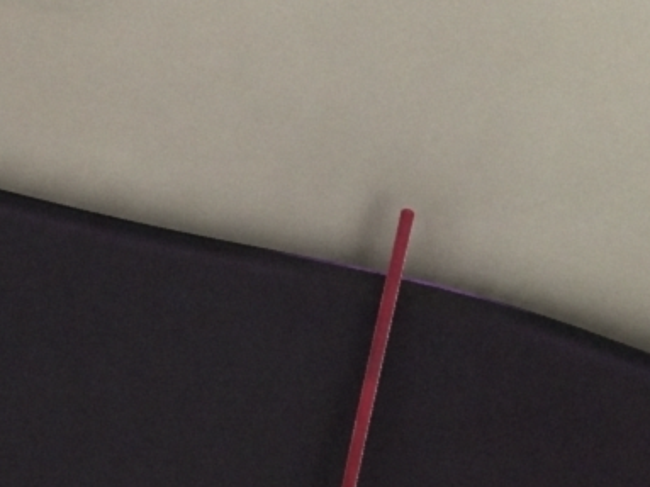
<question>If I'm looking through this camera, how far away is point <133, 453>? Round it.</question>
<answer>17 cm</answer>
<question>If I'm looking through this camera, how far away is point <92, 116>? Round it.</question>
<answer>15 cm</answer>
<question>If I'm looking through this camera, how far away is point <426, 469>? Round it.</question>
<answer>17 cm</answer>
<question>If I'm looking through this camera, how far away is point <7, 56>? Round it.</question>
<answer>15 cm</answer>
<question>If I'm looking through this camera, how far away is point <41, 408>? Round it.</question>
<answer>17 cm</answer>
